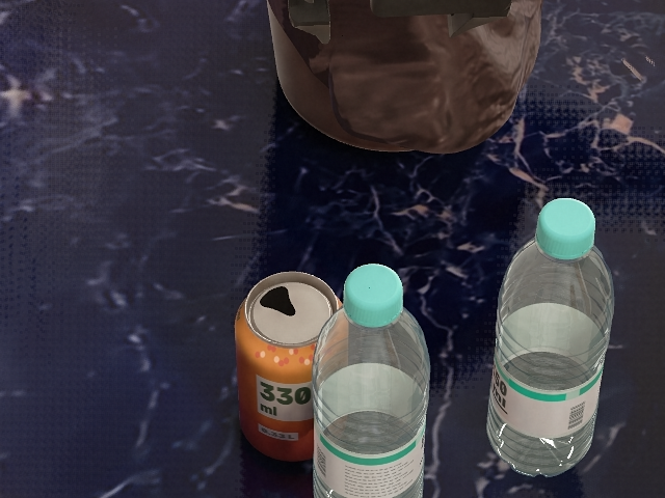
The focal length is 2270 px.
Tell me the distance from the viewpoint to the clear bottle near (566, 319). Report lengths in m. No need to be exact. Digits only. 1.2
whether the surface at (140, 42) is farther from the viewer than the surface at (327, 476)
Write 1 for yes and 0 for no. 1
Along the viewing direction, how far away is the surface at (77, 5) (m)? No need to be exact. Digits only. 1.6
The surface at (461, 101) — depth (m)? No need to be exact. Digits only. 1.4
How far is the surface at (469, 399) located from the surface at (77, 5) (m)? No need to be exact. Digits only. 0.4
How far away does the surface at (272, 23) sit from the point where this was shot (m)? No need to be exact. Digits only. 1.5
